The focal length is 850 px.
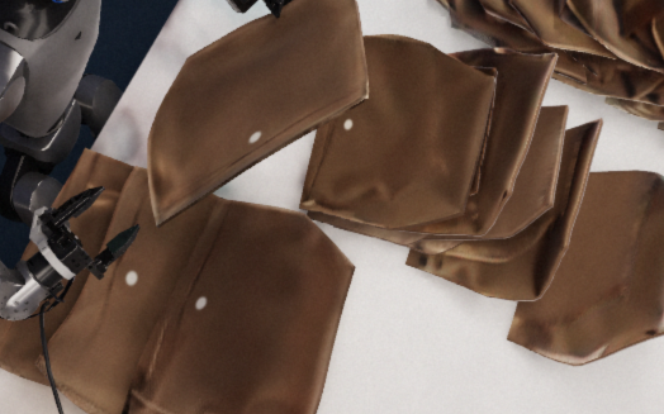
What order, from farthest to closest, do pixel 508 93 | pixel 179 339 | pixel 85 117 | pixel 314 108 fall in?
pixel 85 117
pixel 508 93
pixel 179 339
pixel 314 108

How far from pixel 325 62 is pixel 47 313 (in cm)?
59.4

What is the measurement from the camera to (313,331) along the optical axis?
1.362m

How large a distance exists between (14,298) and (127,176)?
38.4cm

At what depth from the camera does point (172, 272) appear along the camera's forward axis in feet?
4.455

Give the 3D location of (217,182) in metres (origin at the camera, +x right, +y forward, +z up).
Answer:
(-0.160, 1.184, 0.034)

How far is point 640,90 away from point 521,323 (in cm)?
54.0

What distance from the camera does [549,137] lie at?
4.736ft

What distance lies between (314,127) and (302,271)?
1.100 ft

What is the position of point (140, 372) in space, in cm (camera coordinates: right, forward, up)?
(-28.6, 126.8, -24.7)

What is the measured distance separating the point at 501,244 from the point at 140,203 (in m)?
0.606

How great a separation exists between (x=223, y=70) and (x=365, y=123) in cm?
31.5

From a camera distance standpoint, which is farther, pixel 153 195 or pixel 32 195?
pixel 32 195

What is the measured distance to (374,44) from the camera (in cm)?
161.2

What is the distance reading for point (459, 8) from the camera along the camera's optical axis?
1.693 meters

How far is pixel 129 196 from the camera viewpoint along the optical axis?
1.379m

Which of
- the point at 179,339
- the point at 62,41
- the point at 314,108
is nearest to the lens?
the point at 314,108

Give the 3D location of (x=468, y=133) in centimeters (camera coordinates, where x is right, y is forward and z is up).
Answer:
(23.1, 144.3, 12.4)

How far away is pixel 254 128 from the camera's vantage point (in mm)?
1204

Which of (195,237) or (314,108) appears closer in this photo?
(314,108)

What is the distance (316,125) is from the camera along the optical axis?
1.123 m

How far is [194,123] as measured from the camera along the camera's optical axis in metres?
1.284
